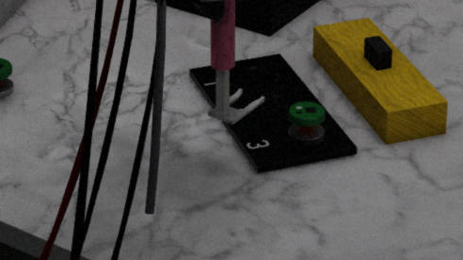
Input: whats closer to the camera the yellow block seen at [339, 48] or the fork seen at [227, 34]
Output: The fork.
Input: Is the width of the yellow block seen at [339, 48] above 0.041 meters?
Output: Yes.
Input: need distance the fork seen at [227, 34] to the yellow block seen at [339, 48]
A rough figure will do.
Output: Roughly 0.2 meters.
